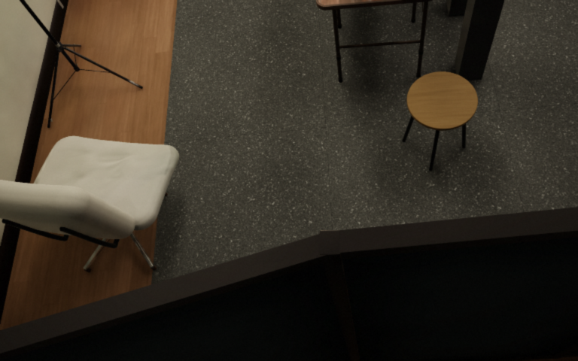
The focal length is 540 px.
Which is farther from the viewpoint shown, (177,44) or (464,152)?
(177,44)

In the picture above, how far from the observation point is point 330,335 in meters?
1.666

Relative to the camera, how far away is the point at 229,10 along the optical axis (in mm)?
3738

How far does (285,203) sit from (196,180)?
0.564 meters

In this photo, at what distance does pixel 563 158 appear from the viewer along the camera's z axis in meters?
2.917

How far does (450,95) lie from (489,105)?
0.576 metres

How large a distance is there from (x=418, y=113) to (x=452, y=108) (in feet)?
0.536

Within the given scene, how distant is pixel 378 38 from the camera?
3447mm

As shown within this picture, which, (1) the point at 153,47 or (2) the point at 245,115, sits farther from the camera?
(1) the point at 153,47

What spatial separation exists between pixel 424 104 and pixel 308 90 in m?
0.885

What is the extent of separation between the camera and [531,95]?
3113mm

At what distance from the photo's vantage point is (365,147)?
311.7cm

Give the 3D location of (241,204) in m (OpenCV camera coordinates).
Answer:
(-0.267, 0.139, 3.069)

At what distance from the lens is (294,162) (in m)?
3.142

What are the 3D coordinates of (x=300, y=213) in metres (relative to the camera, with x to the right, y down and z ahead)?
(0.065, 0.185, 2.993)

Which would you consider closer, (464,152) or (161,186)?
(161,186)

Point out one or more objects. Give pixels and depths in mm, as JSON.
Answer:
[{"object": "chair", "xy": [114, 194], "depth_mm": 2688}, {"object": "stand", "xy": [77, 54], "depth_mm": 3299}, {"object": "stool", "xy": [455, 95], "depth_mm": 2670}]

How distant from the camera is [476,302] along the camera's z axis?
1427mm
